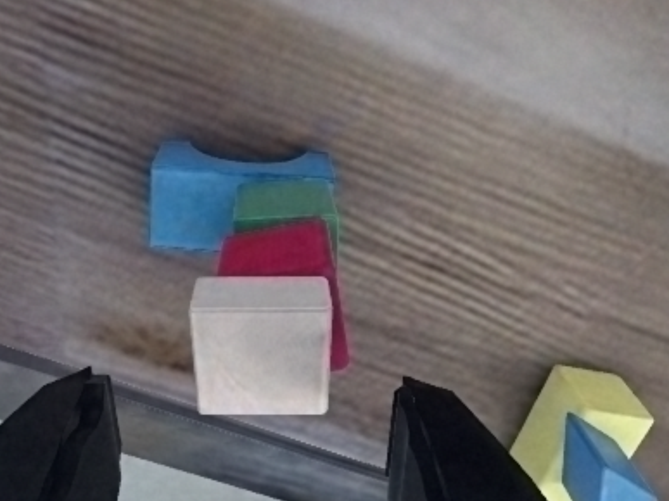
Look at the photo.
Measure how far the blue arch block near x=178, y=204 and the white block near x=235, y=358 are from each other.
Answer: Approximately 7.8 cm
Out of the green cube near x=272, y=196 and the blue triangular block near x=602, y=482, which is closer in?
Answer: The green cube
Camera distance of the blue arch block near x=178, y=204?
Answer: Approximately 18.9 cm
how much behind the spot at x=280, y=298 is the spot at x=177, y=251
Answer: Approximately 10.1 cm
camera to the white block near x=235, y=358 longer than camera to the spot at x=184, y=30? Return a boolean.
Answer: False
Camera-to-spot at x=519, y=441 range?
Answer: Approximately 28.1 cm
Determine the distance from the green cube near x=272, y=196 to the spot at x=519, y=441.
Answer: Approximately 17.8 cm
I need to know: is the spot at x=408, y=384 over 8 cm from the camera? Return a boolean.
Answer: True
